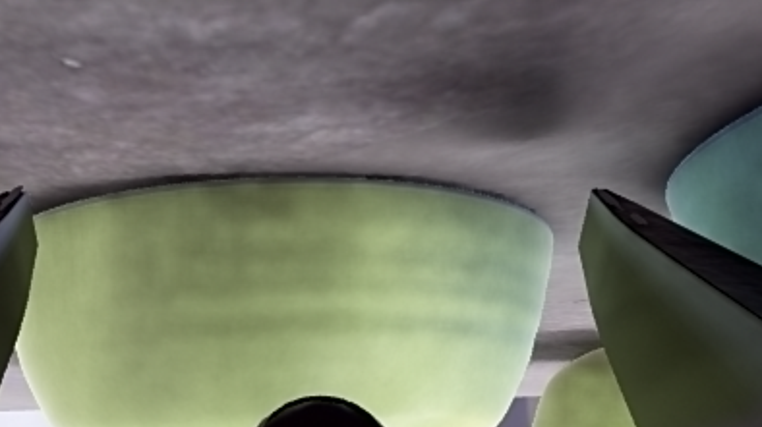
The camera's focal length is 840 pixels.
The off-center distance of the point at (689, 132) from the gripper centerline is 62 millimeters to the right.
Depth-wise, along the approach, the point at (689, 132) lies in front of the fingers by 7 millimeters.
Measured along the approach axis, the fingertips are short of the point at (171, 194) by 12 millimeters.
